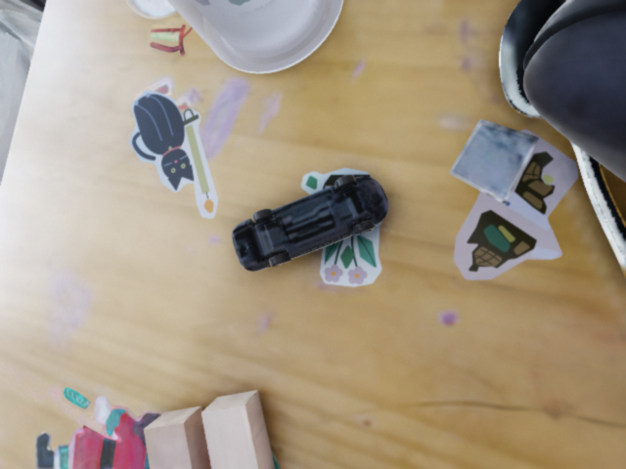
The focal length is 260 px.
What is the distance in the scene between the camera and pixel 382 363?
12.5 centimetres

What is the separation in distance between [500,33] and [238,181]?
15.1cm

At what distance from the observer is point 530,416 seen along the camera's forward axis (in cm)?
11.1

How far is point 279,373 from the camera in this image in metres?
0.14

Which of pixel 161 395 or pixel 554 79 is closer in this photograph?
pixel 554 79

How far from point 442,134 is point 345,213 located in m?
0.06

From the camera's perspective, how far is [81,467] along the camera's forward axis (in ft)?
0.51

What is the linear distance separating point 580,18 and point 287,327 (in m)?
0.16

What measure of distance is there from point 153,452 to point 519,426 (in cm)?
17.4

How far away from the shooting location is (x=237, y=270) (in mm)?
145

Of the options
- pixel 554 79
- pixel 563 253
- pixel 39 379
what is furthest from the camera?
pixel 39 379

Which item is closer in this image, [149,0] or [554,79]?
[554,79]

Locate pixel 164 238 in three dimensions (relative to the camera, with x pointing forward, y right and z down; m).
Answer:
(0.156, -0.090, 0.003)

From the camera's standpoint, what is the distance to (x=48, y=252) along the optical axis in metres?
0.17

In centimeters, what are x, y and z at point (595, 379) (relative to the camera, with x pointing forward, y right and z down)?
(10.8, 11.7, 6.0)

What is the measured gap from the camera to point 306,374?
0.435 ft

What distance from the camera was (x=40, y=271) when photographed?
0.17 meters

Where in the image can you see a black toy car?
(302, 227)
